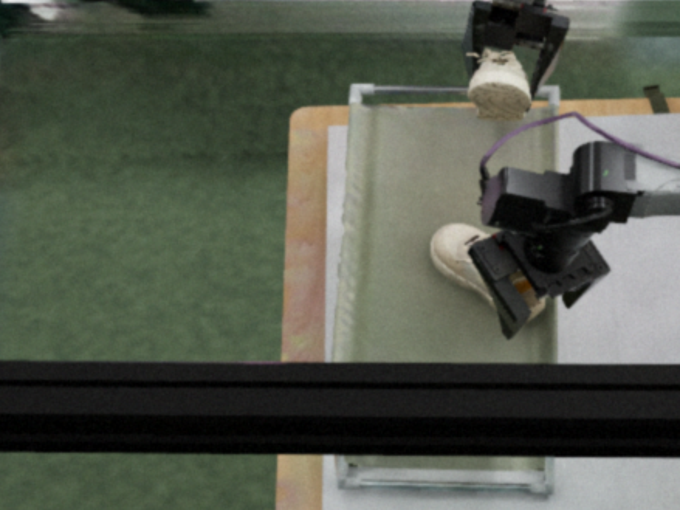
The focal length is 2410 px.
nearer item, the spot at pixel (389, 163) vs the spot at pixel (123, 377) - The spot at pixel (123, 377).
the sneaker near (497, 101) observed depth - 2.90 m.
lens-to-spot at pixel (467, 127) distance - 3.04 m.
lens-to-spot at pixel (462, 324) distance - 2.87 m.
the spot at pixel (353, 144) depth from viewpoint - 3.03 m.
